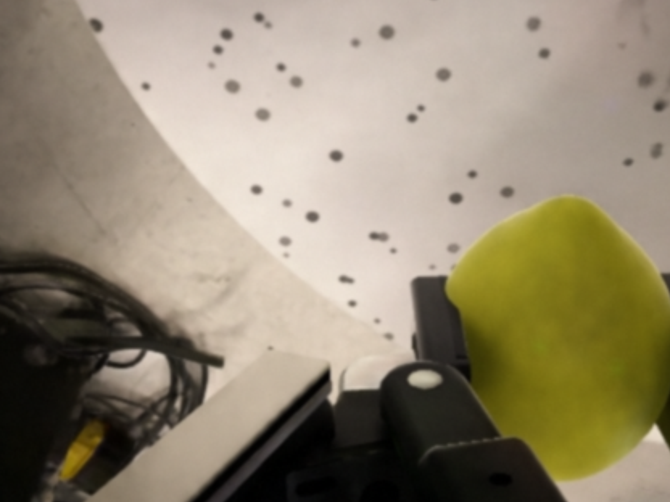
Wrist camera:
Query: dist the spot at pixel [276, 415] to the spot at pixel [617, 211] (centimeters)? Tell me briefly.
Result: 14.5cm or so.
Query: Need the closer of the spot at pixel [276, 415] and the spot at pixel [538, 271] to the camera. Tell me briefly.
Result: The spot at pixel [276, 415], I think.
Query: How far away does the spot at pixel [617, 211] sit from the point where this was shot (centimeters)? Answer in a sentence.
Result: I'd say 22.8cm.
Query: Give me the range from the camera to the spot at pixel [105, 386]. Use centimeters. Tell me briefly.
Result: Somewhere near 114.0cm.
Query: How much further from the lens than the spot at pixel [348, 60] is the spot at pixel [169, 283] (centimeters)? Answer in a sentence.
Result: My estimate is 82.2cm.
